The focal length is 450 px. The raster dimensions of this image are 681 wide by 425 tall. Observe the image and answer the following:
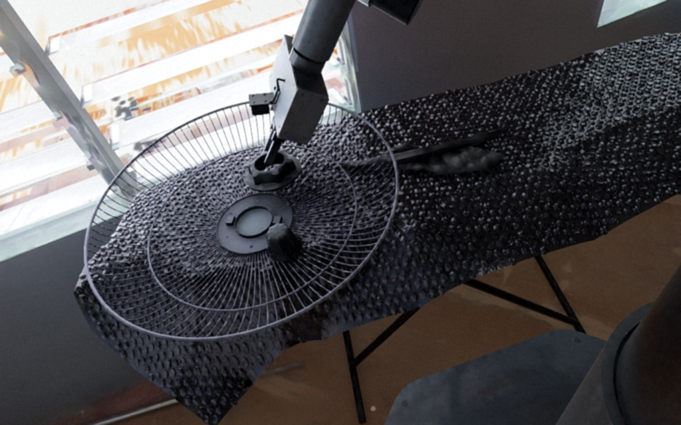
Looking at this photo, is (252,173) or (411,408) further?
(411,408)

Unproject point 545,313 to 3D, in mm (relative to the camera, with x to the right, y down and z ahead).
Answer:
(521, 256, 1155)

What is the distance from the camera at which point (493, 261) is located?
0.607 metres

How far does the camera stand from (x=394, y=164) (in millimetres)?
594

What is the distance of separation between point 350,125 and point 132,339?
47.9cm

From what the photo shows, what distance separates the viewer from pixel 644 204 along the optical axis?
616mm

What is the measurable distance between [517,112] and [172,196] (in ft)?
1.865

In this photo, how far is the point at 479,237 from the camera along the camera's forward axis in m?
0.617

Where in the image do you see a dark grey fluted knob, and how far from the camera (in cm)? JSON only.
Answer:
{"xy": [278, 241], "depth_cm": 57.8}

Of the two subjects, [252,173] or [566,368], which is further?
[566,368]

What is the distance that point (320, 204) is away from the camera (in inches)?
25.77

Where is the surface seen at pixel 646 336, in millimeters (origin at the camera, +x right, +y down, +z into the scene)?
(175, 71, 259)

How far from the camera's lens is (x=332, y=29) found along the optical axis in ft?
1.776

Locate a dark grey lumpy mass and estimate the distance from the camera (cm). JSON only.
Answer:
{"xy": [451, 159], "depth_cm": 66.7}

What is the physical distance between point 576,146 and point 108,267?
0.714 m

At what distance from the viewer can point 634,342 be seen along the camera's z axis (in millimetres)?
281

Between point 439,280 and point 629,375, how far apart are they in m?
0.339

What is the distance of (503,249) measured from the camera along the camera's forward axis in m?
0.610

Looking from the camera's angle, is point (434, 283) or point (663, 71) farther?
point (663, 71)
